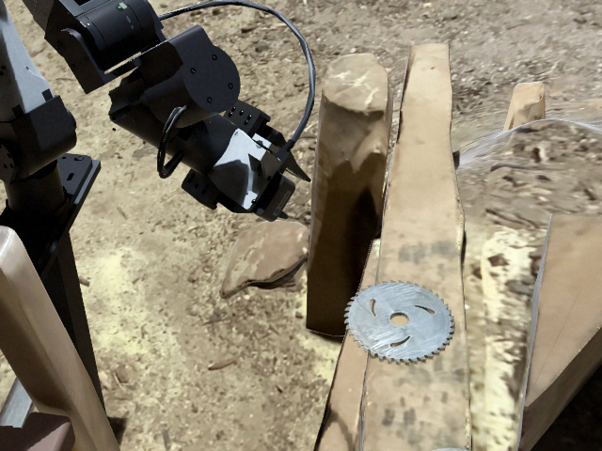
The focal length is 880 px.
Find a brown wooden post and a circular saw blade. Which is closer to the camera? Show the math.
Brown wooden post: at (351, 92), depth ≈ 122.3 cm
Circular saw blade: at (375, 334), depth ≈ 89.2 cm
Compare the depths: 89.2 < 122.3
Closer to the camera: circular saw blade
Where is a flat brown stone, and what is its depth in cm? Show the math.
Location: (253, 251)
Edges: (226, 266), (308, 237)
Span in pixels = sqrt((308 - 226)^2 + (266 - 237)^2) = 87 px
Physical span ≈ 15.8 cm
Depth = focal length * physical span / span in pixels = 880 * 15.8 / 87 = 159.8 cm
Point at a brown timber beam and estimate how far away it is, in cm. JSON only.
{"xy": [419, 408], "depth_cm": 82.9}
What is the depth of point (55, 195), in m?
0.99
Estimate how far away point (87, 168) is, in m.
1.07
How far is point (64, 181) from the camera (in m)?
1.05
